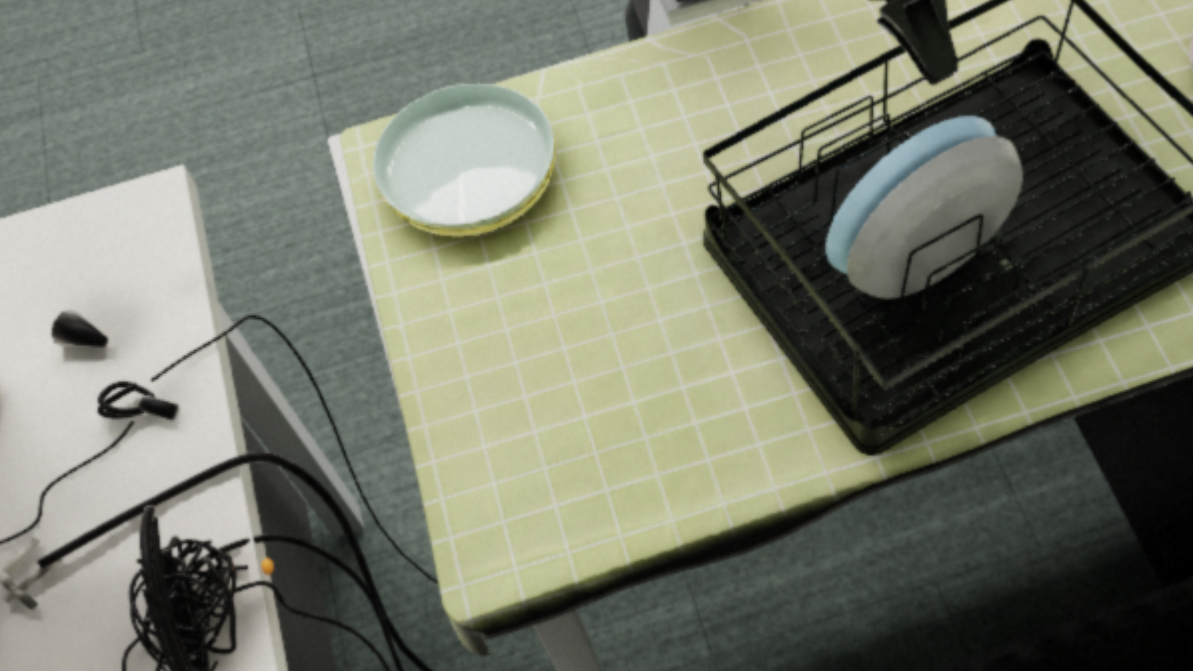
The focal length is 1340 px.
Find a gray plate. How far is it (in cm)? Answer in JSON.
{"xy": [880, 246], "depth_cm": 112.3}
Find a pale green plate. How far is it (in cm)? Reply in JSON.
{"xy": [472, 138], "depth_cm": 138.0}
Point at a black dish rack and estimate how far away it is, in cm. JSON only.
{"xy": [718, 148], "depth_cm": 121.2}
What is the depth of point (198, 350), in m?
1.283
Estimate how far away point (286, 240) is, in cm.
229.9
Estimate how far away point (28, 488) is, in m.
1.225
